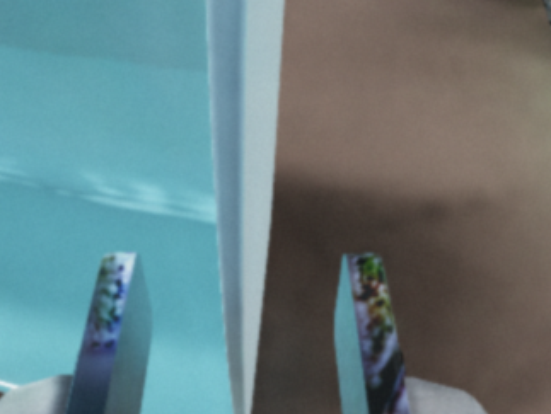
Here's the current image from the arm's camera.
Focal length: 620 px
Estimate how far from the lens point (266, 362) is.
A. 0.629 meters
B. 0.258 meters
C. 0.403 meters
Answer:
B.
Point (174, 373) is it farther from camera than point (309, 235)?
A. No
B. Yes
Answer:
A.
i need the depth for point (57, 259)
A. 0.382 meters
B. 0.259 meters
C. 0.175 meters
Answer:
B.
